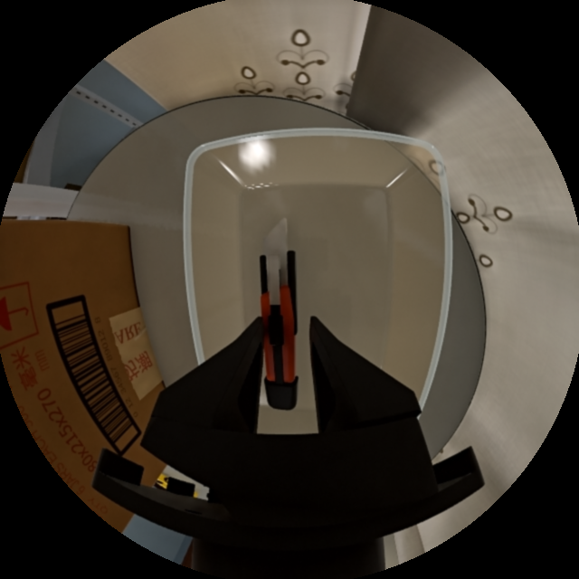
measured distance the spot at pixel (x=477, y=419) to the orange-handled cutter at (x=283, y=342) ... 22.3 cm
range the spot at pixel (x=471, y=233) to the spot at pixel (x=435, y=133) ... 8.2 cm
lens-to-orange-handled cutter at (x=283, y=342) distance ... 11.7 cm
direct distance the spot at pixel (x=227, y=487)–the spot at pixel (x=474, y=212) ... 18.1 cm
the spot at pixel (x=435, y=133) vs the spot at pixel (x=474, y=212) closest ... the spot at pixel (x=435, y=133)
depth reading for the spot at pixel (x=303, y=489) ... 2.7 cm
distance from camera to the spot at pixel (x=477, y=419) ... 11.5 cm
